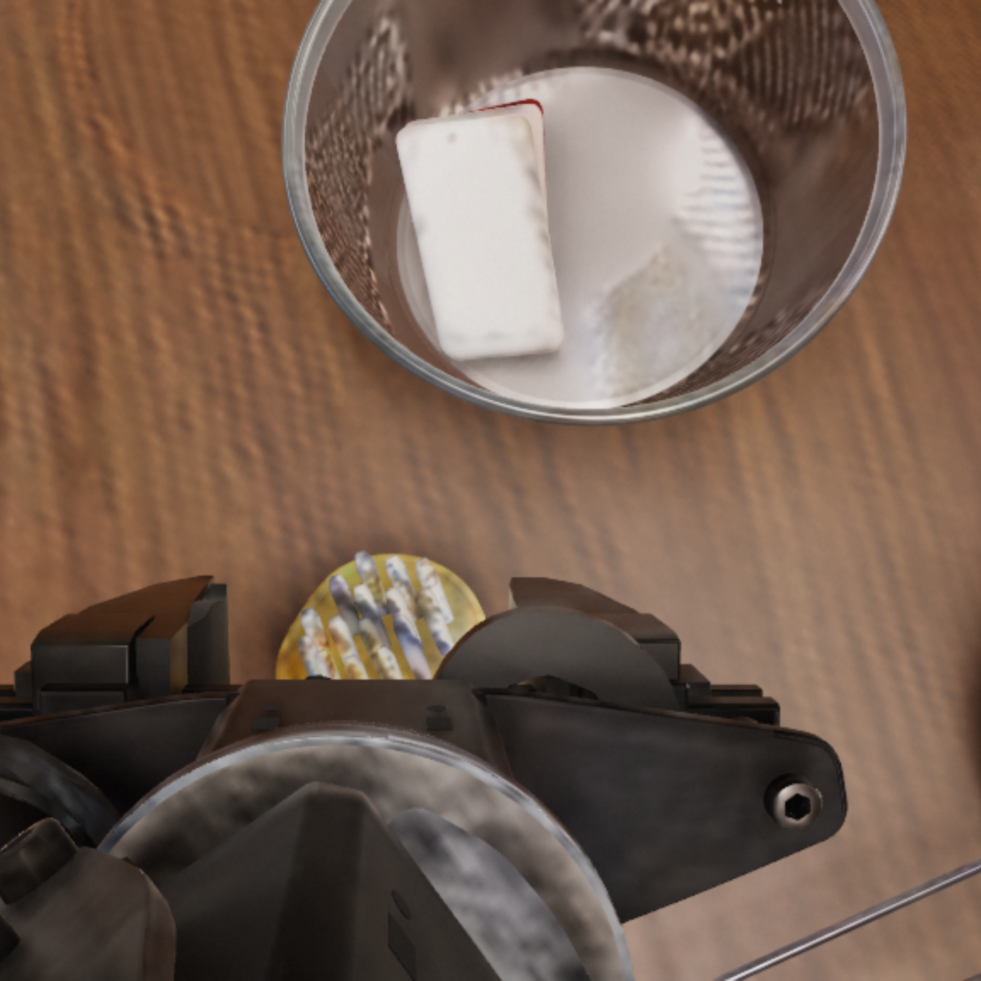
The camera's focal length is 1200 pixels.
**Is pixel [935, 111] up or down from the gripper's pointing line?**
Up

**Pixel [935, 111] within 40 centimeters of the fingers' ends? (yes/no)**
Yes

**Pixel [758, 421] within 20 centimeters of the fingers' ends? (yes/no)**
Yes

